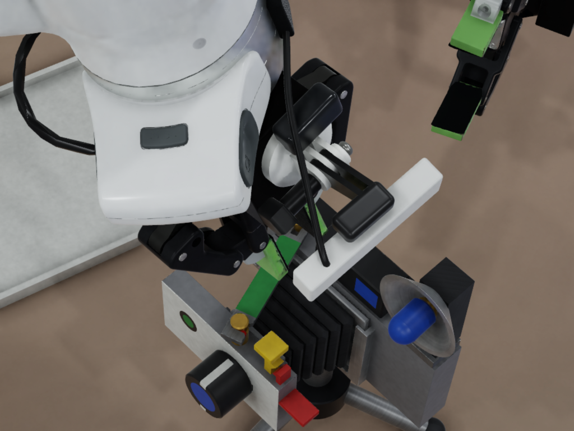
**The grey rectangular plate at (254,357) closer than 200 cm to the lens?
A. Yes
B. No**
A

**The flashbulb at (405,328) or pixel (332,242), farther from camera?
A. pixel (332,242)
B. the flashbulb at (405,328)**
B

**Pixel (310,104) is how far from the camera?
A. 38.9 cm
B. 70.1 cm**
B

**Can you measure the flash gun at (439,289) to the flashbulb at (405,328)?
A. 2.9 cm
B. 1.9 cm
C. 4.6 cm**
A

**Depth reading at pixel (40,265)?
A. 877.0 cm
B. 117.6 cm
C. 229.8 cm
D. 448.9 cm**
B

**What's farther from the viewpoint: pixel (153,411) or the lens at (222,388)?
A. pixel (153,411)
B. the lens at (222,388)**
A

